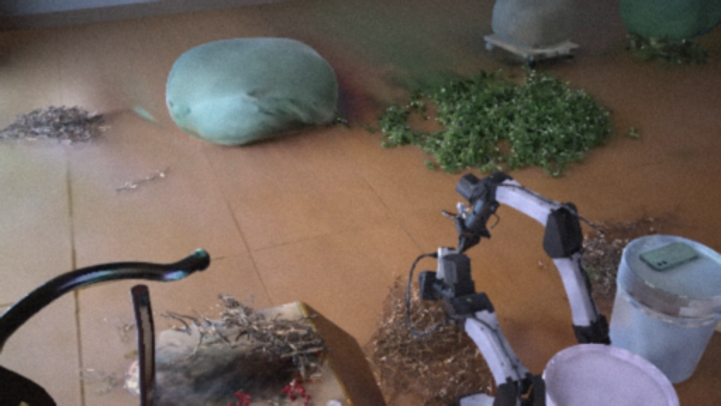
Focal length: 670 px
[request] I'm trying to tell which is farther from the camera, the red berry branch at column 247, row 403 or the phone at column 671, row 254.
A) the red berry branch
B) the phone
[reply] B
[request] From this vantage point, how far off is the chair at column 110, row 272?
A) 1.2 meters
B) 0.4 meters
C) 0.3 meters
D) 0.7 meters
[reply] A
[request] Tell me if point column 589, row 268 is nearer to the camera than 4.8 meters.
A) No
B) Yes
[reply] B
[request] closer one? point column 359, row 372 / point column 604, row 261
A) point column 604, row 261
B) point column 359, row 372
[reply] B
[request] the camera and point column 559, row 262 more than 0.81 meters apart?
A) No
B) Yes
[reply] B
